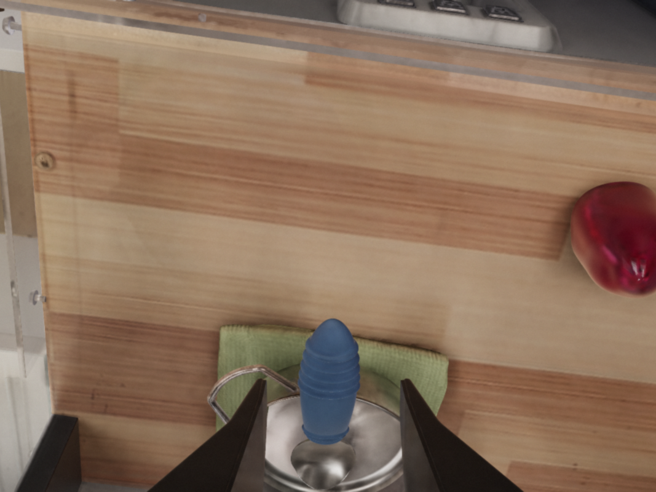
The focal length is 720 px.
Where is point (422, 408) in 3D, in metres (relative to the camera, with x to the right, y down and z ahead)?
(0.025, 0.044, 0.195)

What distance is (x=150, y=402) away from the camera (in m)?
0.357

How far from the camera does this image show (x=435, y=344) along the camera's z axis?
1.100 feet

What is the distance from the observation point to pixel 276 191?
297mm

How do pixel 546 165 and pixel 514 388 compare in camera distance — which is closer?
pixel 546 165

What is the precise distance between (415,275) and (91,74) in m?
0.155

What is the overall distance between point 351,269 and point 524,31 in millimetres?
165

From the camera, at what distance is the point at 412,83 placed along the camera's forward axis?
0.894 feet

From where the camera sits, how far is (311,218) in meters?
0.303

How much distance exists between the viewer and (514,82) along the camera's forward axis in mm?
271

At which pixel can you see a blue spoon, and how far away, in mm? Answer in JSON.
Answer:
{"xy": [324, 423], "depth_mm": 296}

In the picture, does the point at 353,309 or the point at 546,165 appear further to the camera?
the point at 353,309

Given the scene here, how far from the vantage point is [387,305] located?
32.5cm

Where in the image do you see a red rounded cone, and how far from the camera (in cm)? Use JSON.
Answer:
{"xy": [620, 218], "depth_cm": 27.1}

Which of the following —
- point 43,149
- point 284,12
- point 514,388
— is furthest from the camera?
point 284,12

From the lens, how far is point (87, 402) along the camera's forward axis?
0.358m

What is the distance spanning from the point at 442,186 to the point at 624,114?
7.4 centimetres

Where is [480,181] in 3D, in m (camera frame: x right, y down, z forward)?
(0.062, -0.026, 0.293)

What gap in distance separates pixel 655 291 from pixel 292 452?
180 millimetres
